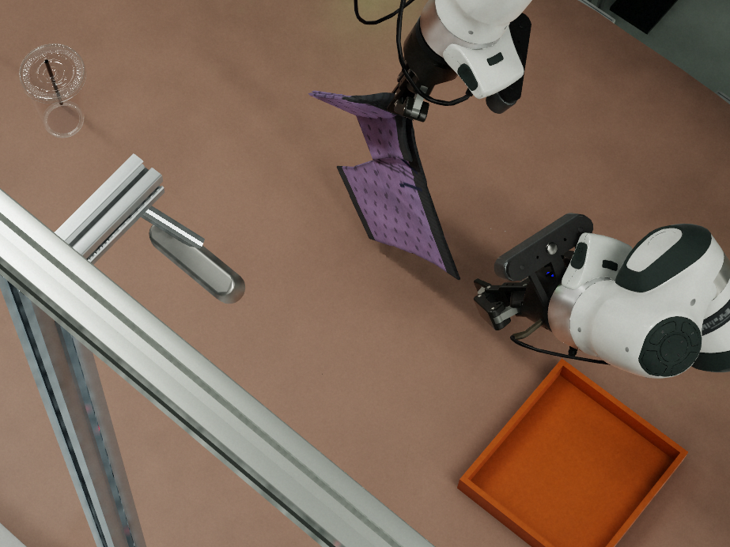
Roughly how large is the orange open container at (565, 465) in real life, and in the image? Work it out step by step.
Physical span ≈ 24.0 cm
Opposite edges: (518, 536), (623, 403)
Apparent span = √((623 − 518)² + (536 − 403)²) = 169 px
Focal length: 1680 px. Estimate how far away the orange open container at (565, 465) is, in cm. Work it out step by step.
Depth = focal length × physical span / apparent span = 1680 × 24.0 / 169 = 238.6 cm
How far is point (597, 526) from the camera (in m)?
2.277
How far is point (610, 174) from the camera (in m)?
2.510
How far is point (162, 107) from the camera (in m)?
2.583
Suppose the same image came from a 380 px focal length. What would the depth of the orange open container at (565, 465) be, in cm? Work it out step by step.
Depth = focal length × physical span / apparent span = 380 × 24.0 / 169 = 54.0 cm
